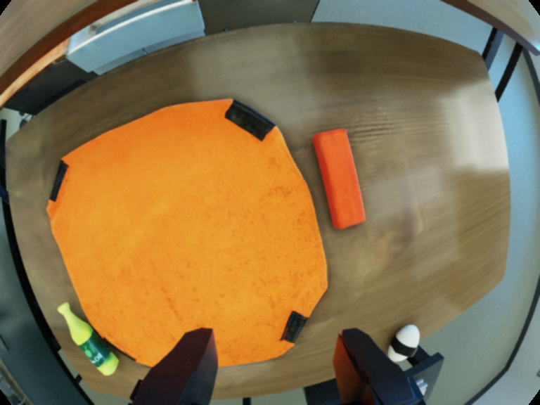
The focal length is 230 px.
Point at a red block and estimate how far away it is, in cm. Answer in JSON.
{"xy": [335, 147], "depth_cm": 18.6}
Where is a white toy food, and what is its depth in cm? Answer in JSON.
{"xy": [399, 346], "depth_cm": 20.4}
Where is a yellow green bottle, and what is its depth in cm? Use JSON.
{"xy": [89, 340], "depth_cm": 17.4}
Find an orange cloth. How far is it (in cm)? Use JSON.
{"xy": [221, 252], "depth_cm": 20.0}
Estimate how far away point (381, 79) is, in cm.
19.9
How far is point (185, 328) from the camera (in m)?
0.204
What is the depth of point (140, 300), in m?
0.197
